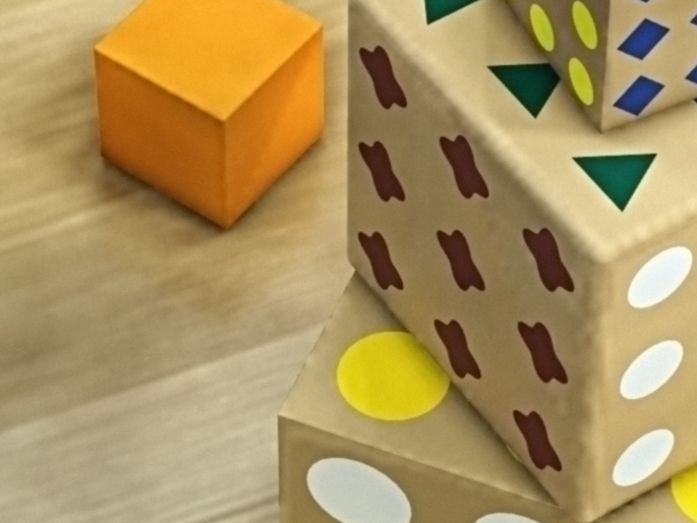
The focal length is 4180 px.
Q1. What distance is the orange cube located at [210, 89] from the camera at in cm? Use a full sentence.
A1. From the look of it, the orange cube located at [210, 89] is 63.3 cm from the camera.

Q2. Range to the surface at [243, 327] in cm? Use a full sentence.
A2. The depth of the surface at [243, 327] is 63.7 cm.

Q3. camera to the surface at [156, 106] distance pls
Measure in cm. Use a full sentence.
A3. From where the picture was taken, the surface at [156, 106] is about 63.8 cm away.

